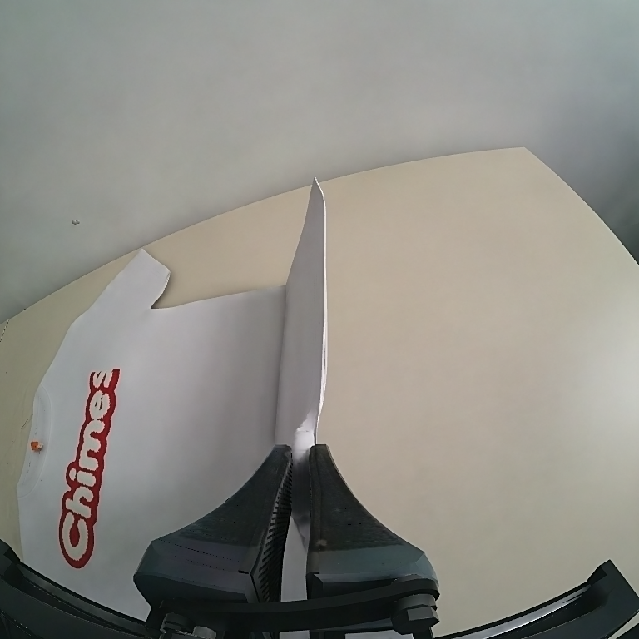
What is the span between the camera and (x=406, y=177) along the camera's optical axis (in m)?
0.455

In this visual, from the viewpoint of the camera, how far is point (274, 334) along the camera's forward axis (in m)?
0.345

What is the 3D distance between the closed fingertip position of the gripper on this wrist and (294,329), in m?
0.164

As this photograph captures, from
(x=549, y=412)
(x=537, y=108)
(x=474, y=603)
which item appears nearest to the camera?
(x=474, y=603)

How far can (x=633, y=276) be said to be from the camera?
262mm

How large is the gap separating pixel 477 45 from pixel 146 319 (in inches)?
25.41

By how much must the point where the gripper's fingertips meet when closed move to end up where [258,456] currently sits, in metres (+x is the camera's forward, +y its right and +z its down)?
(0.161, -0.050, 0.073)

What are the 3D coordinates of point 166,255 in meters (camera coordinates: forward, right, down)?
(0.497, -0.267, -0.113)

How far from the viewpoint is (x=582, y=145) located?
0.430 meters

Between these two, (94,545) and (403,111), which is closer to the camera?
(94,545)

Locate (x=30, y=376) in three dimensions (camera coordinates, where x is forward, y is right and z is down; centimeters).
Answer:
(43.9, -58.6, 11.6)

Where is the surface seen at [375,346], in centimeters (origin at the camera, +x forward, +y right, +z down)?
(31.0, 5.6, 2.7)

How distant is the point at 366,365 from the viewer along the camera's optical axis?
0.301 m

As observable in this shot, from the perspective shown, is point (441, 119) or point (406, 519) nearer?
point (406, 519)

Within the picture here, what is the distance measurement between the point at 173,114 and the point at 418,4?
0.384 meters

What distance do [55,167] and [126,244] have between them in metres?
0.217

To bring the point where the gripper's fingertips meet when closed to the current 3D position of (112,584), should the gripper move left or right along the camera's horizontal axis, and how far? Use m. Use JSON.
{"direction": "left", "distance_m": 0.229}

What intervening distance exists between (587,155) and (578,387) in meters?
0.595

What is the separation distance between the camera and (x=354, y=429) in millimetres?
269

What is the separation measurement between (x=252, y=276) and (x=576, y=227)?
0.463 metres

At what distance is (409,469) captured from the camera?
9.36 inches

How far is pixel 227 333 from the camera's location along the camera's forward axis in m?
0.362

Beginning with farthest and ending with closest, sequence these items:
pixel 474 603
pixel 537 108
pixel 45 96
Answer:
pixel 537 108
pixel 45 96
pixel 474 603

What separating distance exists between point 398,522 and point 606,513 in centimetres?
19.9

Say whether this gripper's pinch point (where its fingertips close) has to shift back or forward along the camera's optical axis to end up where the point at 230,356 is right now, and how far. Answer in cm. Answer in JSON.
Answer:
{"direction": "forward", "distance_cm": 23.2}

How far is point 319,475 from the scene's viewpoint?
85mm

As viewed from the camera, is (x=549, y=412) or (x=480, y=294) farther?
(x=480, y=294)
